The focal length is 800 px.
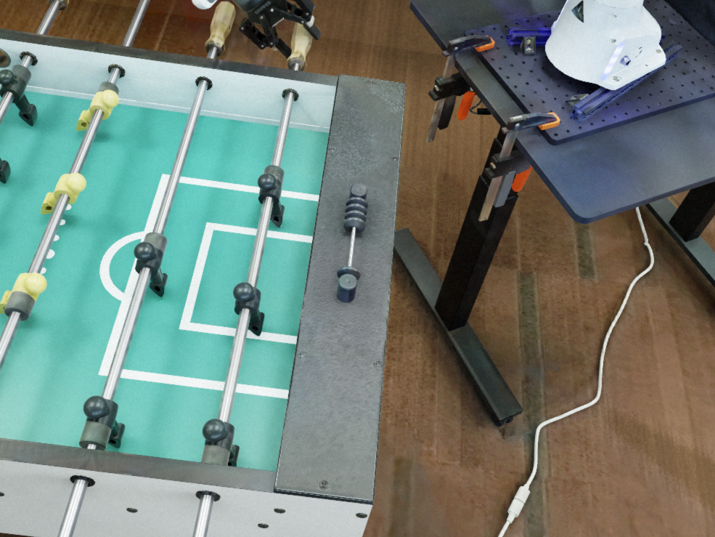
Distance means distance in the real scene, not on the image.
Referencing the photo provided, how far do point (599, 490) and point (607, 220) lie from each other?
85.0 cm

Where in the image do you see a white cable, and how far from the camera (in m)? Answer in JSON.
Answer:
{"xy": [520, 502], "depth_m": 1.810}

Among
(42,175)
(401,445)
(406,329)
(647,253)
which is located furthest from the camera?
(647,253)

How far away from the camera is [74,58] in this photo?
4.422ft

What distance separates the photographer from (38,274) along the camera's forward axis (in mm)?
1074

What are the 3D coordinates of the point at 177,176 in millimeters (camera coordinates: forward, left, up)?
(1228, 277, 142)

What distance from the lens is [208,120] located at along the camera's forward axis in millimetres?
1418

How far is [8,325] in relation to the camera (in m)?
1.046

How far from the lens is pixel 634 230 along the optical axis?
2.356m

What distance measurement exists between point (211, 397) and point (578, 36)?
0.844 meters

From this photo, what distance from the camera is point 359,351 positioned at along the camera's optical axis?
1.038 meters

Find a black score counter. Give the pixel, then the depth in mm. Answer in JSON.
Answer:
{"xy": [346, 285], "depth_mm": 1059}

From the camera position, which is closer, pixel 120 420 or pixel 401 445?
pixel 120 420

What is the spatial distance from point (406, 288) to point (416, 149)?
1.731ft

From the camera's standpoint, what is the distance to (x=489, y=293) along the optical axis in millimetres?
2168

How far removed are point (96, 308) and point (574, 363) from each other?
131.7cm

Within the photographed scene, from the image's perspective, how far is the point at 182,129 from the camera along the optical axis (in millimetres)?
1399

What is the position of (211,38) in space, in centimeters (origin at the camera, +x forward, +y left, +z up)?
(141.1, 25.8, 40.6)

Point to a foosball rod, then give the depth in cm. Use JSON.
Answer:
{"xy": [247, 296], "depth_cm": 108.4}

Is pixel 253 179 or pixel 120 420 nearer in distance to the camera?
pixel 120 420
